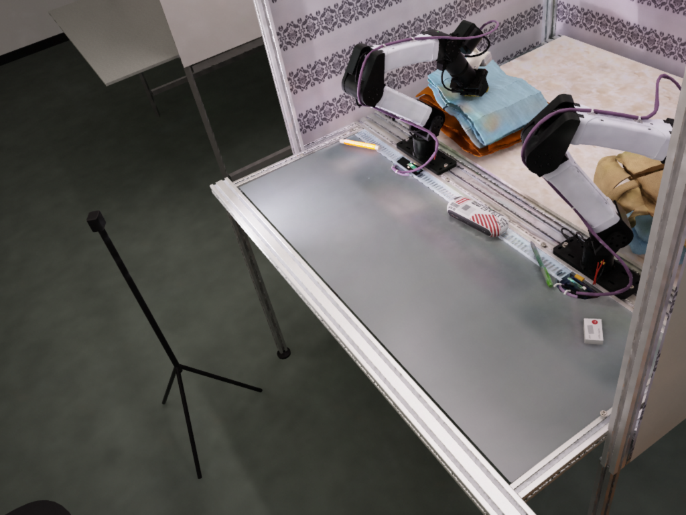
From the viewpoint of this shot, is the small white box at pixel (594, 332) under 7 ft away?
=> Yes
Along the viewing direction, how far away is the point at (300, 115)?
=> Somewhere near 6.2 ft.
Give me the direct distance from the point at (579, 55) to the small white box at pixel (594, 332).
=> ~3.9 ft
How far from the camera would you say the point at (579, 55) is?
=> 6.8 ft.
How much is the distance from the point at (544, 39) to the point at (605, 385)?
=> Looks like 4.9 ft.
Checking: how far is the point at (255, 3) from my camera right now?
=> About 5.3 ft from the camera.
